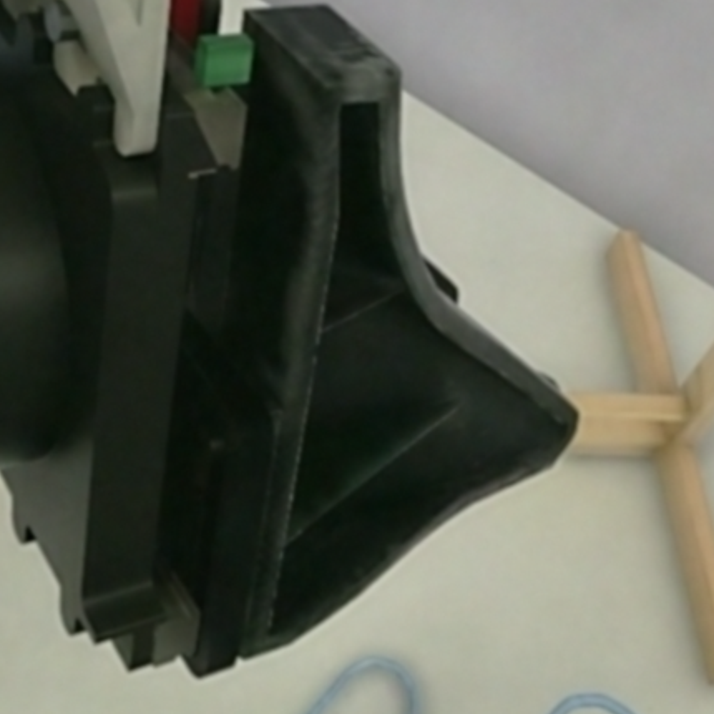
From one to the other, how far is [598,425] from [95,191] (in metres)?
0.606

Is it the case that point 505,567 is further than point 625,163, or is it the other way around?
point 625,163

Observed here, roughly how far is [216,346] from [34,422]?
0.086ft

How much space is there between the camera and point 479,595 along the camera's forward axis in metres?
0.728

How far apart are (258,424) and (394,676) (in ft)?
1.697

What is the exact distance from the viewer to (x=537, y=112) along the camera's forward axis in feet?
2.894

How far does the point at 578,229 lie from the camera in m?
0.884

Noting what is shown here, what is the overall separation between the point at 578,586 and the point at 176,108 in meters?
0.605

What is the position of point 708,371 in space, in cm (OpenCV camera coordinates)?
(18.1, 0.8, 74.2)

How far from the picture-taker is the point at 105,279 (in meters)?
0.179

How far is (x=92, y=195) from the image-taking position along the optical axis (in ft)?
0.584

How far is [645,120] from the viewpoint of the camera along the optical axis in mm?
841

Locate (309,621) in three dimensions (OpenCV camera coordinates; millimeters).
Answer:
(-7, 41, 234)

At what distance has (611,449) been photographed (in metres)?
0.784

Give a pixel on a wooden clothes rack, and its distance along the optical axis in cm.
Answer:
(633, 427), 76.4 cm

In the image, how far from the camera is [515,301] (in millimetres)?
840

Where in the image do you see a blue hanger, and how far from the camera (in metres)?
(615, 706), 0.479 metres
